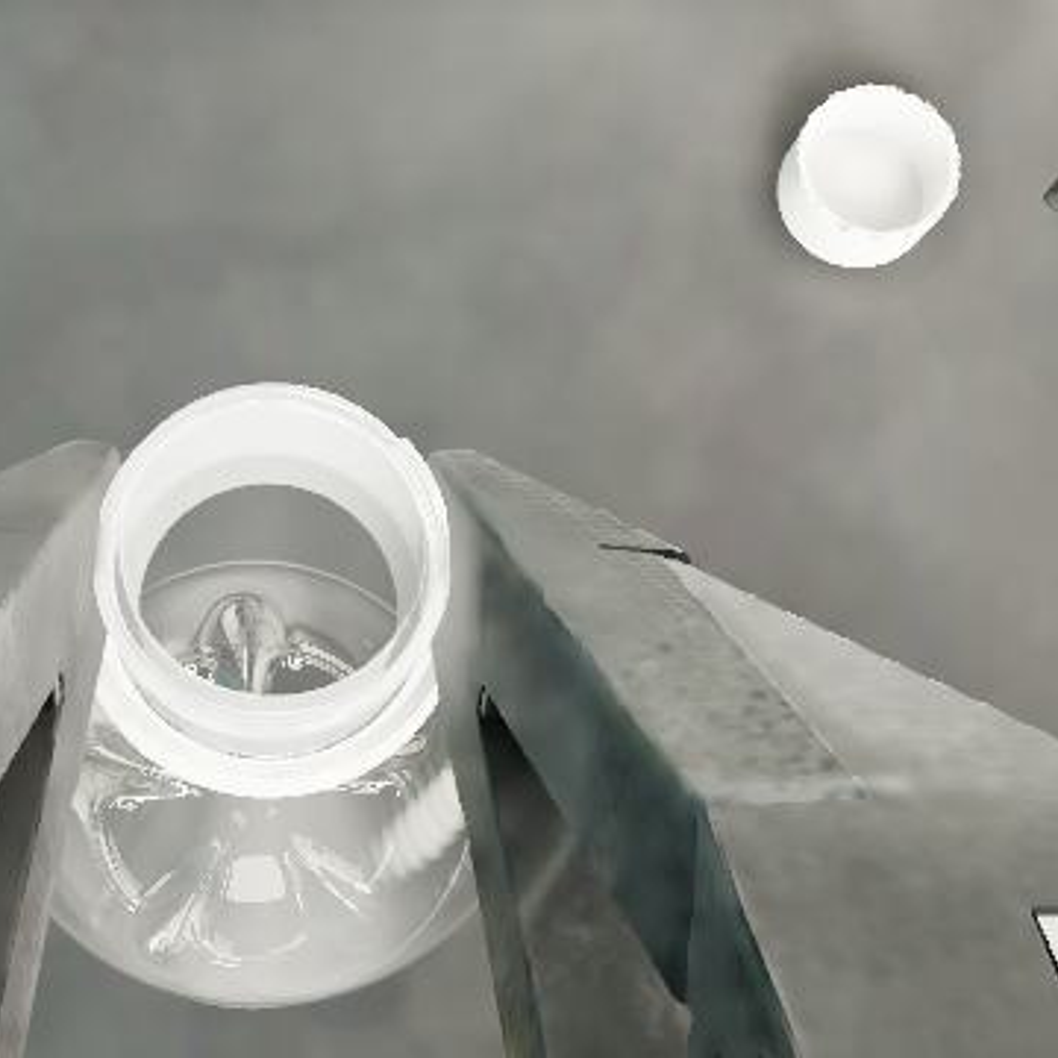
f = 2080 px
Depth of the white bottle cap @ [906, 171] from the viewer in centimeters? No need to be exact. Just the number. Answer: 40
Hey, how wide's the white bottle cap @ [906, 171] in centimeters? No need to be exact. Just the number. Answer: 3
